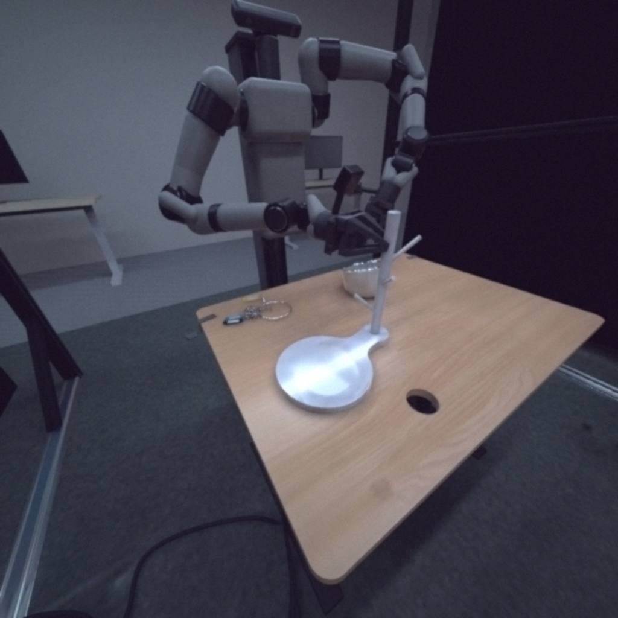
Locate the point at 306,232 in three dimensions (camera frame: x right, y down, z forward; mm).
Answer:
(-4, -162, 530)

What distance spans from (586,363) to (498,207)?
992 millimetres

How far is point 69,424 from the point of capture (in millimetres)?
1055

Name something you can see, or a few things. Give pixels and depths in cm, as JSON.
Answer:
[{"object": "silver key ring", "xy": [233, 320], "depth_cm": 61.4}, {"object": "white peg stand", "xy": [310, 375], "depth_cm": 43.0}]

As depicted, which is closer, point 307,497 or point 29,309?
point 307,497

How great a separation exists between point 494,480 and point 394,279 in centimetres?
88.6

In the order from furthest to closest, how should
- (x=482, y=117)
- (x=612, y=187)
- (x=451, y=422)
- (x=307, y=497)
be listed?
(x=482, y=117)
(x=612, y=187)
(x=451, y=422)
(x=307, y=497)

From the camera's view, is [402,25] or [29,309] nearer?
[29,309]

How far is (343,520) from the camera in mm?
271

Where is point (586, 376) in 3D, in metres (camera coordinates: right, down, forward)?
(1.286, 0.311, 1.156)

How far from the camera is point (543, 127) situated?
3.374 ft

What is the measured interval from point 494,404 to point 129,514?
3.454 feet

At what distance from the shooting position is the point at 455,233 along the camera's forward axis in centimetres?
184.3

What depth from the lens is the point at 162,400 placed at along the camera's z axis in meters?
1.16

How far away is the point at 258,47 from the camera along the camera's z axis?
2.118 ft

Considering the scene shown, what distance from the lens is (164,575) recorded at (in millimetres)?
658

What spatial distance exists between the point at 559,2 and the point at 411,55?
1230 millimetres

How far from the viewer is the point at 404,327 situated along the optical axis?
573 mm
